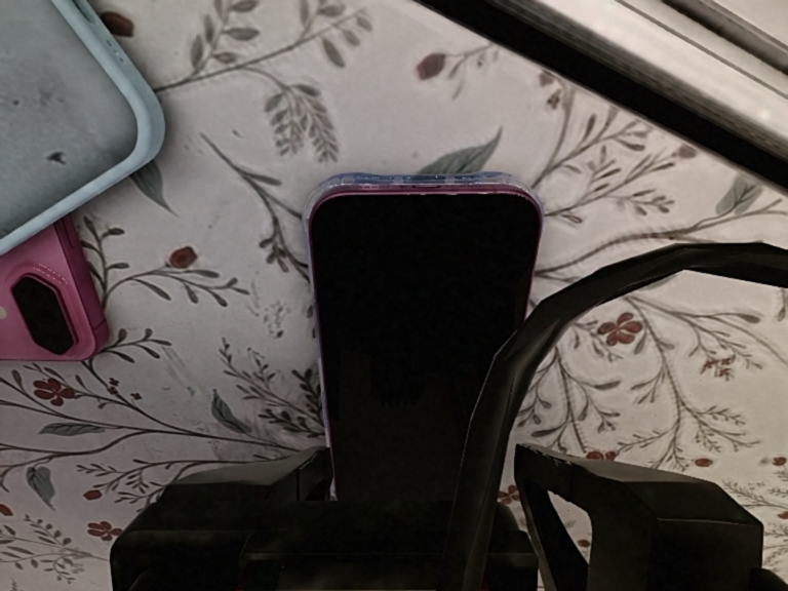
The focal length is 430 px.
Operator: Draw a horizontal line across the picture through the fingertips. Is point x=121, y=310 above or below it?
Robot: above
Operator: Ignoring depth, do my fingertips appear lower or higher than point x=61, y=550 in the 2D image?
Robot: higher
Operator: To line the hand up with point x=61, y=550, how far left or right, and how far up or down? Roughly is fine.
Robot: left by 19 cm, down by 9 cm
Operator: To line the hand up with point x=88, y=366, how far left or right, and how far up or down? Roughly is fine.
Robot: left by 13 cm, up by 3 cm
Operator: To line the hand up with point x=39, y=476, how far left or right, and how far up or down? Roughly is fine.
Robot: left by 18 cm, down by 3 cm
